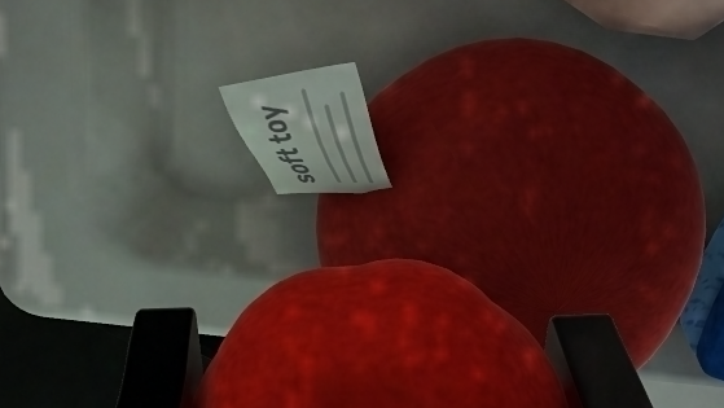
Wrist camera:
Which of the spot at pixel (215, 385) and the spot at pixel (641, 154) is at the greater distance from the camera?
the spot at pixel (641, 154)

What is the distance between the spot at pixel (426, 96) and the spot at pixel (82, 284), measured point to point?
0.104 meters

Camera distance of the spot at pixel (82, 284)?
0.214 meters

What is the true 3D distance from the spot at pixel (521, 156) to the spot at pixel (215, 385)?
0.072 meters

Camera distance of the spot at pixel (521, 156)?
0.146 meters

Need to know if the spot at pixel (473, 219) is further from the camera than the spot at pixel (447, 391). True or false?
true

